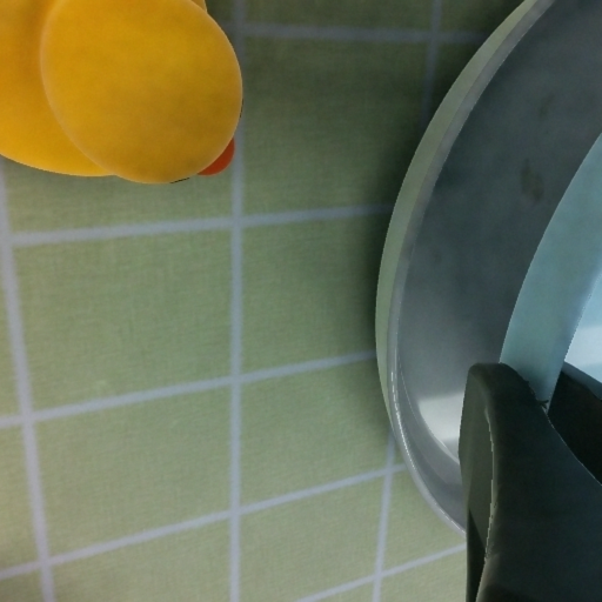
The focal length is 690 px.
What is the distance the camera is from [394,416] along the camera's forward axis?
0.161 m

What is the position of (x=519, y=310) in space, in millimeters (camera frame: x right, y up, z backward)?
(38, -2, -121)

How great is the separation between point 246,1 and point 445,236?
7.3 centimetres

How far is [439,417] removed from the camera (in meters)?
0.194

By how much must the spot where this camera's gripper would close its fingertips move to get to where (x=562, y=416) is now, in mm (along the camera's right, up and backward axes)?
(4, 0, 12)

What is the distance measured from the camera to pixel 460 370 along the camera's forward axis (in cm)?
19.1

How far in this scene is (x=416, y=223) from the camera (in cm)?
14.4

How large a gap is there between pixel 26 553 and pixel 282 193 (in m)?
0.101

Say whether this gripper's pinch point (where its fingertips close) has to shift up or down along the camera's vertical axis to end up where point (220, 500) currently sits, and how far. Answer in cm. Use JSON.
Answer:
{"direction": "down", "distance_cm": 3.2}

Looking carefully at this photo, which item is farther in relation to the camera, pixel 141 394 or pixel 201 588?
pixel 201 588

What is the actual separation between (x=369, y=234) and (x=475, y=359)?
2.04 inches

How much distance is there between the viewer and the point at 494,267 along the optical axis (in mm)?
183

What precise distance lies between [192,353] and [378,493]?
0.078 m

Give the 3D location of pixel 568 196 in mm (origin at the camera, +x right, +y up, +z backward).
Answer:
(45, 17, -115)

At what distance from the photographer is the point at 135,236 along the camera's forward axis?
14.2cm

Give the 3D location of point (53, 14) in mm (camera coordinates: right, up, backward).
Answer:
(-35, 40, -97)

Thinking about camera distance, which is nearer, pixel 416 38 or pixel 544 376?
pixel 544 376

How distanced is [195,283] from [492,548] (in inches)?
3.89

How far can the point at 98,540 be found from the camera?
165mm

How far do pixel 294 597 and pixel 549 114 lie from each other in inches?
5.96

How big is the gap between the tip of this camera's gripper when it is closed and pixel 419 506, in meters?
0.097

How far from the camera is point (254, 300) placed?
16.0cm

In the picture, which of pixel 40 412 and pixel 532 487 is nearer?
pixel 532 487

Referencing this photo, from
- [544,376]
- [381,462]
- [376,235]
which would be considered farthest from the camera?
[381,462]

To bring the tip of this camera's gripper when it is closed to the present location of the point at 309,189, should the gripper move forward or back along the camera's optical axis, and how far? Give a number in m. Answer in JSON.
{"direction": "forward", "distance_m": 0.032}

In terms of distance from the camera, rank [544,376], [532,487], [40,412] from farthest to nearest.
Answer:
[40,412]
[544,376]
[532,487]

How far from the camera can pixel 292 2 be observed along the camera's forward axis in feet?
0.457
